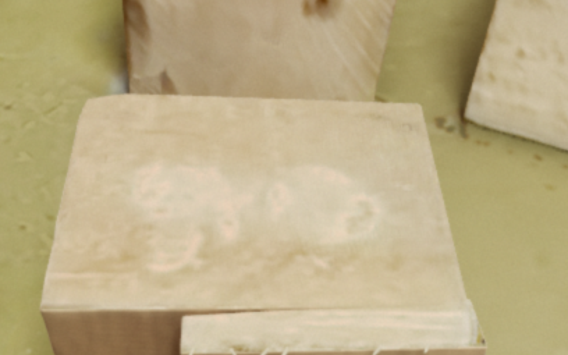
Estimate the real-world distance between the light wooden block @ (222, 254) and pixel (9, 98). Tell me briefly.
Looks like 167 mm.
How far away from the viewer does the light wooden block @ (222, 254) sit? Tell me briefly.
Roughly 179 mm.
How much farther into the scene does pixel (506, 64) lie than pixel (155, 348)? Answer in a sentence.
The gap is 123 mm.
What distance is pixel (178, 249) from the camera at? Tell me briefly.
About 179 mm from the camera.
